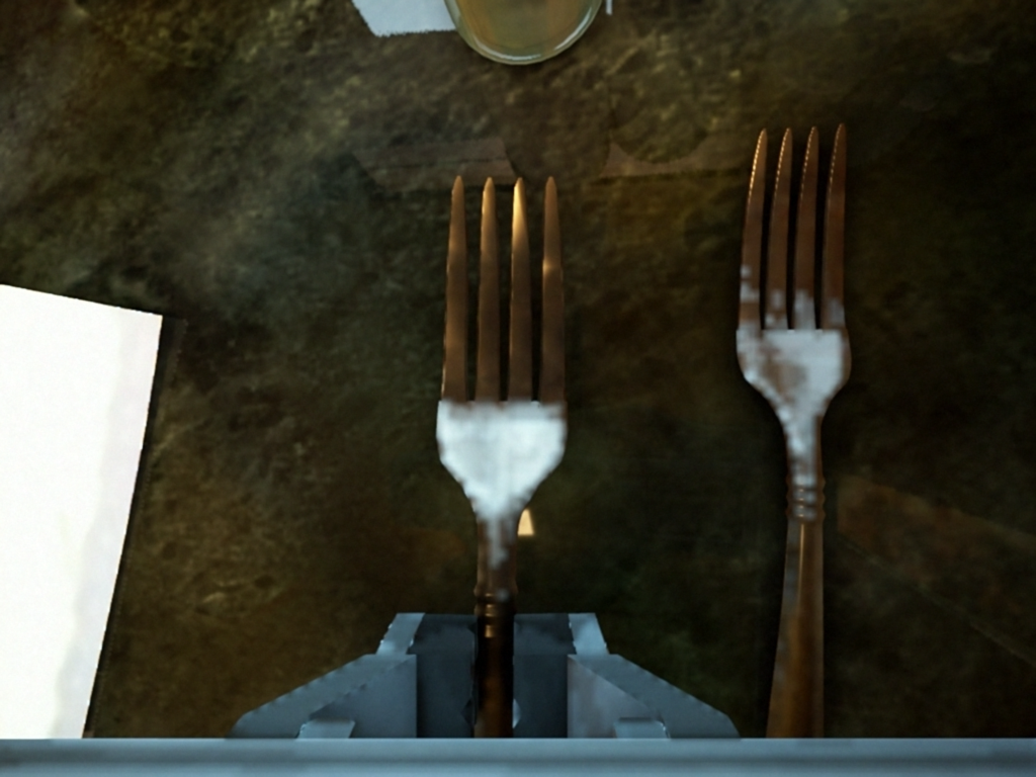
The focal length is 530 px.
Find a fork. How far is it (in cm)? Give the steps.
Location: (511, 468)
Opposite edges: (440, 456), (562, 458)
Size in pixels = √((562 - 440)² + (458 - 456)²) = 122 px
True size ≈ 2.3 cm
Distance from the camera = focal length · true size / size in pixels = 530 · 2.3 / 122 = 10.0 cm
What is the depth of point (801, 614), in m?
0.119
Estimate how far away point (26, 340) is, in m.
0.166
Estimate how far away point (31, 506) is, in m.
0.166
